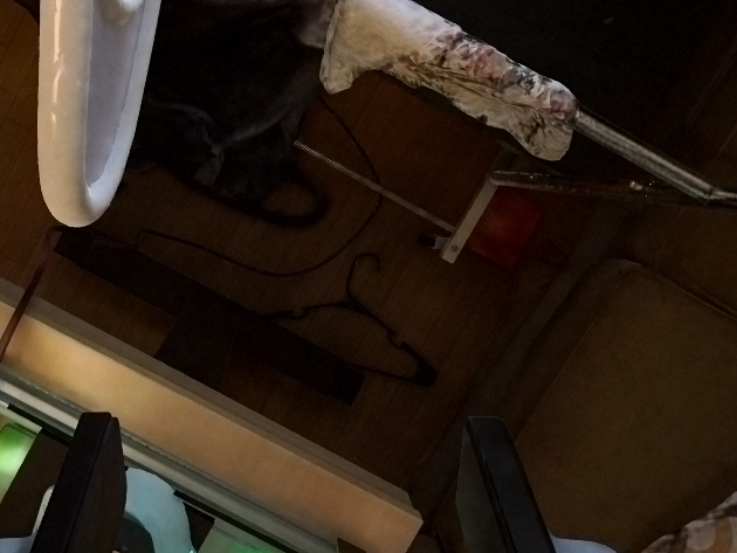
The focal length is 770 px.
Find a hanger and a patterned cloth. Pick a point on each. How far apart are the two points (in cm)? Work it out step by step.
Hanger: pixel (425, 370), depth ≈ 160.6 cm
Patterned cloth: pixel (362, 39), depth ≈ 74.3 cm
Difference across the image ≈ 52.2 cm
Depth difference = 160.6 - 74.3 = 86.3 cm
Distance = √(difference across the image² + depth difference²) = √(52.2² + 86.3²) = 100.9 cm
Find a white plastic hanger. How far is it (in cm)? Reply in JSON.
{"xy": [89, 35], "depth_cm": 10.4}
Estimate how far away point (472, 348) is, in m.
1.606
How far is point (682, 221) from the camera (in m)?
1.129
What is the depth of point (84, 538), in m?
0.118
